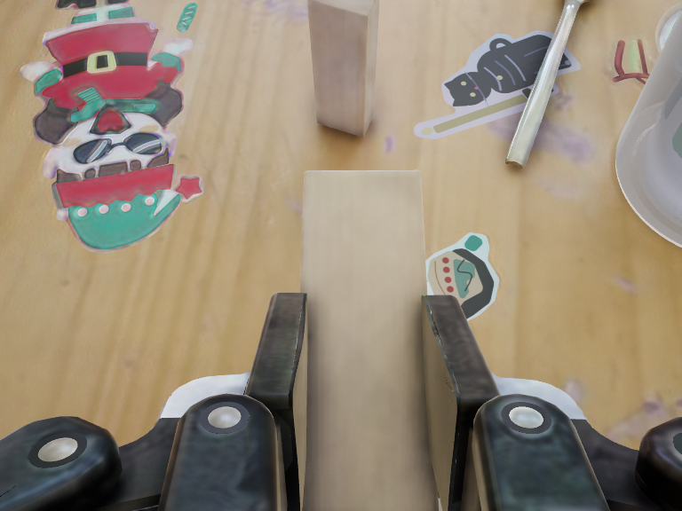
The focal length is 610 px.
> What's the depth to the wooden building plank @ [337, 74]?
26.3 cm, roughly.
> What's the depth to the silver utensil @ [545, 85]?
29.7 cm, roughly.
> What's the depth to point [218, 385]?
9.1 cm, roughly.
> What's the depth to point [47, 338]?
25.6 cm, roughly.
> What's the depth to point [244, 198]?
28.4 cm, roughly.
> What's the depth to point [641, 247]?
27.0 cm, roughly.
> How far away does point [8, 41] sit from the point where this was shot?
That's 32.7 cm.
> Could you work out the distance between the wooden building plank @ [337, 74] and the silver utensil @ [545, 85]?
Best guess: 10.6 cm.
